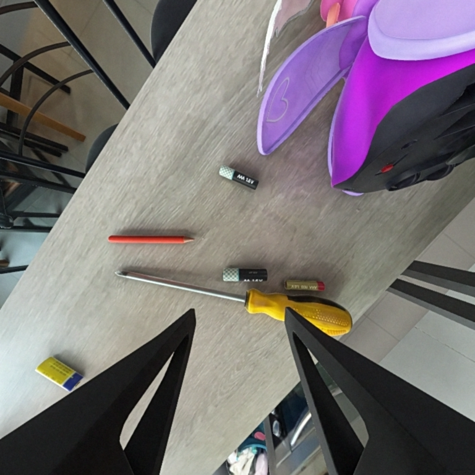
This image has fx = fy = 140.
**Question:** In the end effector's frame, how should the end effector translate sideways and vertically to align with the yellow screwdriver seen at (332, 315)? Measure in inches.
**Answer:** 3.6 right, 1.1 down

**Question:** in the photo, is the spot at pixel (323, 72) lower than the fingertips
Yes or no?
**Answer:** No

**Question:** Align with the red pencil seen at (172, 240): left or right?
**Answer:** left

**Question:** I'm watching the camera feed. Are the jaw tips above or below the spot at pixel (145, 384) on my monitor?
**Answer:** Above

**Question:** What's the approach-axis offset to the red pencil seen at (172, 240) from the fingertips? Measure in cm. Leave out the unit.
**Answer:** 6.7

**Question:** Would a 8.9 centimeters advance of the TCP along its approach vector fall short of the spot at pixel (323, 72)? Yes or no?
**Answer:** No

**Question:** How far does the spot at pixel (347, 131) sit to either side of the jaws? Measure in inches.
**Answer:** 3.0 right

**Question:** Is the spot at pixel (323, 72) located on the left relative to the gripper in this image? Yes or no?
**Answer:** No

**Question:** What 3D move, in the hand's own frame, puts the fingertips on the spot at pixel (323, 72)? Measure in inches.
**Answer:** 2.8 right, 7.3 up, 2.8 forward

